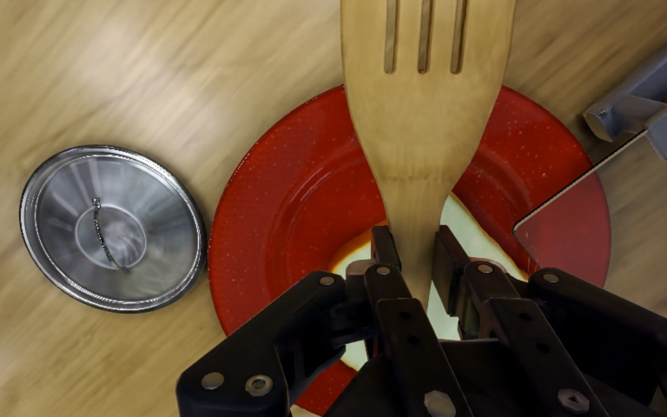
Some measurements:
Input: Is the gap between the fingertips and the silver pot lid seen at <109, 236> smaller than 10 cm?
Output: No.
